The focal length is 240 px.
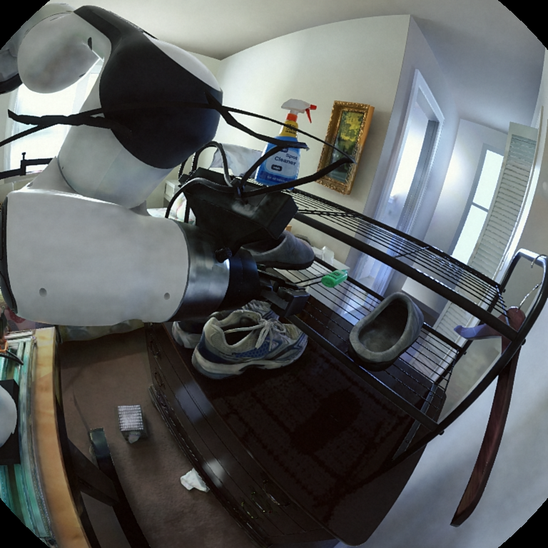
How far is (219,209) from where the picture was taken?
0.214 m

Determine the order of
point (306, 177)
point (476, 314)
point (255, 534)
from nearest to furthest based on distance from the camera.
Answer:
point (306, 177), point (476, 314), point (255, 534)

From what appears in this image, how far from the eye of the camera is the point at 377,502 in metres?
0.245

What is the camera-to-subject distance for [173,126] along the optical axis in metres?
0.111

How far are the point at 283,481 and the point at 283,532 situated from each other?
0.333 metres

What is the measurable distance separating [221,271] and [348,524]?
406 millimetres

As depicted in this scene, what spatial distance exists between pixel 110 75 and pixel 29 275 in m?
0.115

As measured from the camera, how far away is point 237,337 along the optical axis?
500 mm

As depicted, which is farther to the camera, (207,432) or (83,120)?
(207,432)

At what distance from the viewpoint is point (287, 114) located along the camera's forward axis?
1.832 feet

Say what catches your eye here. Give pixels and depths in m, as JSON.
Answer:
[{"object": "grey slipper", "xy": [403, 315], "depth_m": 0.482}, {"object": "brown wooden hanger", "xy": [508, 372], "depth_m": 0.169}, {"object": "dark brown furniture", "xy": [248, 482], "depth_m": 0.409}, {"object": "black metal shoe rack", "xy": [512, 335], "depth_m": 0.171}]

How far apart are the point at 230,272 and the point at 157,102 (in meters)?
0.153

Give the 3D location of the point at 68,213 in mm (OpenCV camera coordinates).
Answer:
(-111, -33, 96)

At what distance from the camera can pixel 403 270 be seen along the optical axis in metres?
0.270

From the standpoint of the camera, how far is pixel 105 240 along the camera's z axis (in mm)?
112

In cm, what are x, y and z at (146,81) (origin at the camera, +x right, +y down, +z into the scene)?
(-6.7, -10.1, 8.8)

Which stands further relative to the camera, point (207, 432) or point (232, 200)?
point (207, 432)

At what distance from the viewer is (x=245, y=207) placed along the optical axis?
0.199 m
